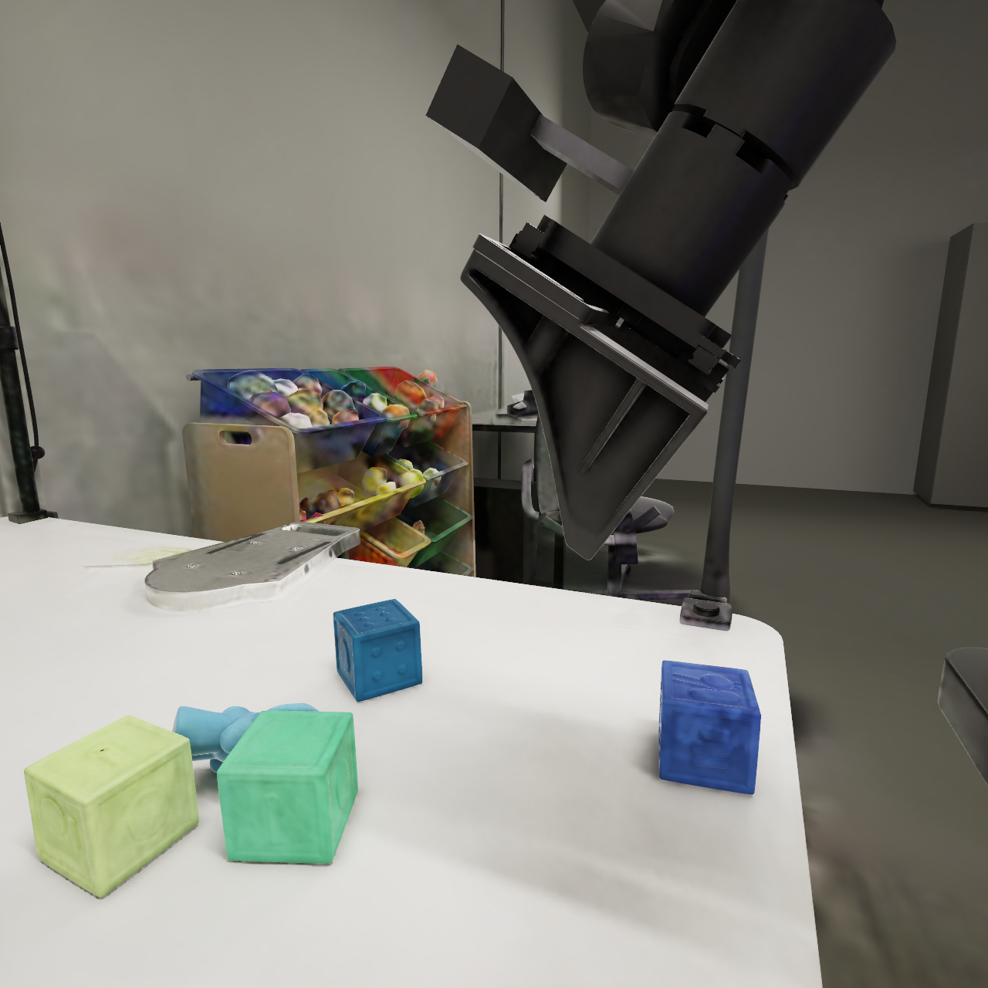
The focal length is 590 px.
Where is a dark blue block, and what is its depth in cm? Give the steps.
Pixel: (362, 636)
Opposite edges: (369, 603), (388, 693)
Size in the image = sqrt((388 - 369)^2 + (693 - 603)^2) = 92 px
Actual size ≈ 7.5 cm
Distance = focal length * actual size / size in the image = 590 * 7.5 / 92 = 48.1 cm
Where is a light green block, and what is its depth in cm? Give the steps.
Pixel: (113, 823)
Opposite edges: (82, 738), (147, 863)
Size in the image = sqrt((147 - 82)^2 + (863 - 738)^2) = 141 px
Actual size ≈ 7.4 cm
Distance = focal length * actual size / size in the image = 590 * 7.4 / 141 = 31.0 cm
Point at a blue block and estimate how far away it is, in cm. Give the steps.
Pixel: (695, 739)
Opposite edges: (703, 787), (713, 665)
Size in the image = sqrt((713 - 703)^2 + (787 - 665)^2) = 122 px
Actual size ≈ 7.4 cm
Distance = focal length * actual size / size in the image = 590 * 7.4 / 122 = 35.8 cm
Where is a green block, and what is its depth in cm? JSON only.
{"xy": [291, 756], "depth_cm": 30.6}
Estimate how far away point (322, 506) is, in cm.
137.3
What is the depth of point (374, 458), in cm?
178.1
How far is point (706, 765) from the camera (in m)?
0.352
